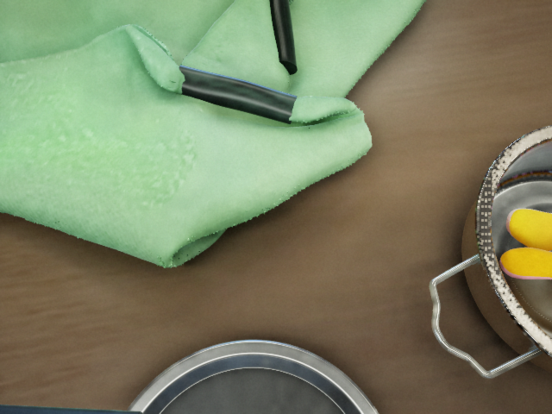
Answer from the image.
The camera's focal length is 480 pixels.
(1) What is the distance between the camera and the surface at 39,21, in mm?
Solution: 223 millimetres
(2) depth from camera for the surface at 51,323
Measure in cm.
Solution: 17.6 centimetres
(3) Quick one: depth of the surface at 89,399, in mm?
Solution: 167 millimetres
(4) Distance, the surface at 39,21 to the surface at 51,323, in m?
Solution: 0.141 metres
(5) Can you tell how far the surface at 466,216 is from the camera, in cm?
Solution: 20.0 centimetres
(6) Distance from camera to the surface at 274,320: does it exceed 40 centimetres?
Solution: No
